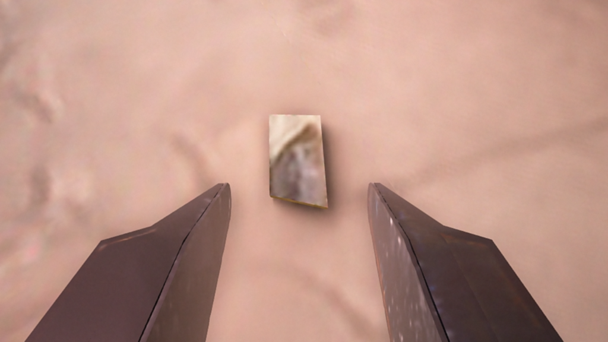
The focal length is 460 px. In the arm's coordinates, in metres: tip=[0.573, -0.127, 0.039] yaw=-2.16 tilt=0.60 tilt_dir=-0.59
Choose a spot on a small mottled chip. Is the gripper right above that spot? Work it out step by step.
Small mottled chip: pixel (295, 179)
Going straight down, the gripper lands at: (299, 205)
Error right in the image: about -0.001 m
Error up in the image: about 0.005 m
Image right, in the arm's axes = (cos(yaw), sin(yaw)) = (cos(-2.16), sin(-2.16)) = (-0.556, -0.831)
Image up, in the arm's axes = (-sin(yaw), cos(yaw)) = (0.831, -0.556)
Move = error right * image right + error up * image up = -0.001 * (-0.556, -0.831) + 0.005 * (0.831, -0.556) = (0.005, -0.002) m
New position = tip + move = (0.573, -0.127) + (0.005, -0.002) = (0.578, -0.129) m
Length of the move = sqrt(0.005^2 + (-0.002)^2) = 0.005 m
Lined up (within 0.02 m)? 0.005 < 0.02, so yes
